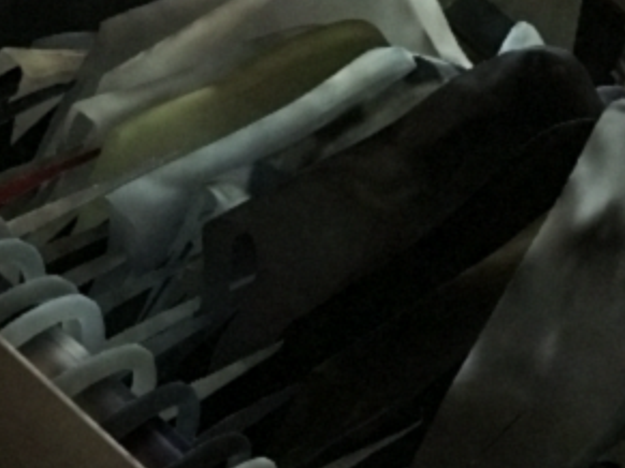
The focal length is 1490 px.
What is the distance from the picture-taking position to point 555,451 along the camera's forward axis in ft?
1.714

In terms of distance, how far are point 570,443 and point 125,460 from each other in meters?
0.182

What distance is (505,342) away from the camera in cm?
54.0

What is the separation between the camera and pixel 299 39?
665mm

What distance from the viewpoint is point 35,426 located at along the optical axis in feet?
1.364

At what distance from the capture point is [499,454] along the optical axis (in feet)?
1.759

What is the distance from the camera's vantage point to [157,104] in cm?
63.1

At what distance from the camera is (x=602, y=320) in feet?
1.786

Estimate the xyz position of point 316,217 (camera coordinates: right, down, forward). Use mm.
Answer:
(2, -6, 576)

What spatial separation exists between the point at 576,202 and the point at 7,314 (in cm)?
22.8

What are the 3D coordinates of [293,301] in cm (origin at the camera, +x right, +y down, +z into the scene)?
(-0.7, 2.6, 57.1)

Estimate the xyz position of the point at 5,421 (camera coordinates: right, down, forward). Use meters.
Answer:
(-0.085, 0.052, 0.417)

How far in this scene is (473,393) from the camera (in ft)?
1.748

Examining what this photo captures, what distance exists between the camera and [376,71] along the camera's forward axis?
0.659m
